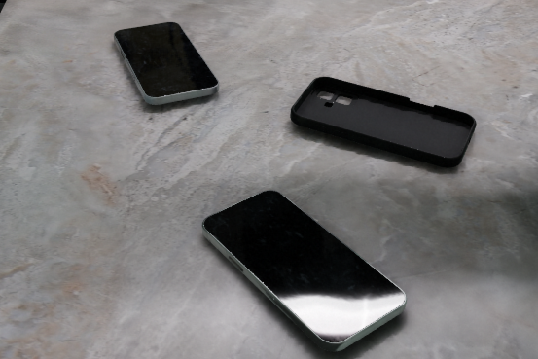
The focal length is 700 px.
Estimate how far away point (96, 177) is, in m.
0.559
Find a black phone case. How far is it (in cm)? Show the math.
Pixel: (445, 137)
Edges: (300, 96), (468, 144)
Size in pixels = √((468 - 300)² + (144 - 96)²) = 175 px
Real size ≈ 15.2 cm
Distance = focal length · real size / size in pixels = 700 · 15.2 / 175 = 60.8 cm
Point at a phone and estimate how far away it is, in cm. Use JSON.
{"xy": [177, 78], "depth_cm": 64.9}
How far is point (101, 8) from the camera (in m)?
0.782
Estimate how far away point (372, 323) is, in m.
0.432
